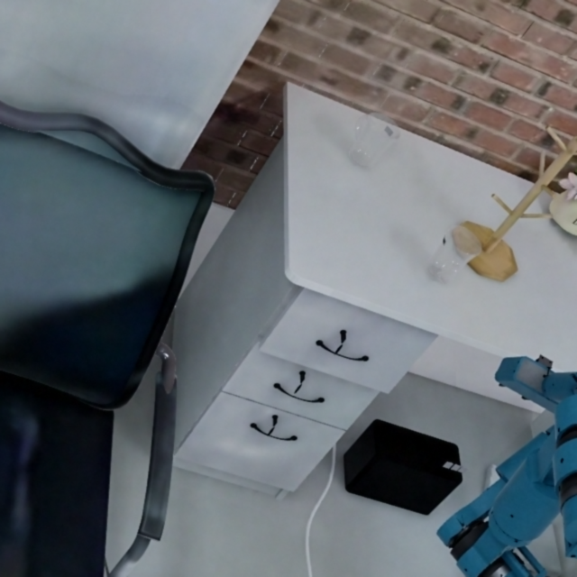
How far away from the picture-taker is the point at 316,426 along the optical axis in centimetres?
276.7

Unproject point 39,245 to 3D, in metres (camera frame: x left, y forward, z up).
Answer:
(0.409, 2.067, 0.070)

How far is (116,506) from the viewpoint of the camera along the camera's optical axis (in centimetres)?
275.9

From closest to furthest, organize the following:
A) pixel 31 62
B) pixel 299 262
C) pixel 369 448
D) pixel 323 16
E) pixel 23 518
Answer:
pixel 31 62 < pixel 23 518 < pixel 299 262 < pixel 323 16 < pixel 369 448

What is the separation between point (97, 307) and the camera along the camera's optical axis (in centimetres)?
213.1

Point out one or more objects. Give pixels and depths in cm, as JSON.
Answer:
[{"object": "clear glass cup", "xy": [368, 143], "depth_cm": 265.3}, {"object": "clear mug", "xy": [460, 239], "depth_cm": 255.7}, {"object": "drawer", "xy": [233, 424], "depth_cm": 275.8}, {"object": "black box", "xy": [417, 475], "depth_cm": 305.8}, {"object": "wooden mug tree", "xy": [495, 264], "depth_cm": 268.8}]

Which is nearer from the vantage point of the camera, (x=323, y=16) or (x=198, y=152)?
(x=323, y=16)

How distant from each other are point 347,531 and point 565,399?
59.01 inches

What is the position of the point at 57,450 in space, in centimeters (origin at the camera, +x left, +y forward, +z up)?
(40.8, 222.1, -28.5)

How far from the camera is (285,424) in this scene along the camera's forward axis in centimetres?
276.0

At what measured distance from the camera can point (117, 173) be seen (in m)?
2.047

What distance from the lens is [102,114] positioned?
80.21 inches

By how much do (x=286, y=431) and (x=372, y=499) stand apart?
1.502 ft

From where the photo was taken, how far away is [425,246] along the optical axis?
262.8 cm

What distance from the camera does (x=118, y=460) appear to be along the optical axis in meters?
2.843

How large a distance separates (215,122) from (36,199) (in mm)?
905

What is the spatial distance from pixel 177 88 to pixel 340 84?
85.6cm

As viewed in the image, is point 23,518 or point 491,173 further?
point 491,173
